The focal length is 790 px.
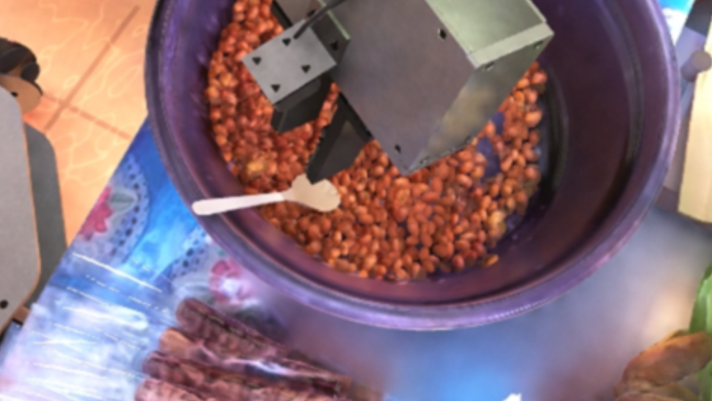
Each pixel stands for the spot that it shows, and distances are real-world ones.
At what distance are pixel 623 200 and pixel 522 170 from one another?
0.340ft

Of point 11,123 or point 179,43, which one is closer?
point 179,43

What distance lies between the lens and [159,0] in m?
0.512

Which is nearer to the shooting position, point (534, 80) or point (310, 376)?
point (310, 376)

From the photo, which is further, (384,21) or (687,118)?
(687,118)

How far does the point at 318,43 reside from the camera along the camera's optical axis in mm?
358

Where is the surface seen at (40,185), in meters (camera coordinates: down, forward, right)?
(-0.025, 1.359, -0.532)

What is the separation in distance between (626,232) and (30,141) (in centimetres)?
117.0

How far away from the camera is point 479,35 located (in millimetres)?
291

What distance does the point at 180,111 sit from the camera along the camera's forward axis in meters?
0.513

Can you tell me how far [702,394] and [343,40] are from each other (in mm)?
343

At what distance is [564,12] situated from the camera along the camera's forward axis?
0.589m

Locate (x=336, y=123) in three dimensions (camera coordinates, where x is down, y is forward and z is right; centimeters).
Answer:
(-3.9, 39.6, -1.0)

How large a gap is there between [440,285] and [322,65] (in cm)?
22.5

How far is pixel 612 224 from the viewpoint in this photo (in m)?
0.482

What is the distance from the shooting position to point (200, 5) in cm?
54.2

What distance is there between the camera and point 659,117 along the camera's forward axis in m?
0.506
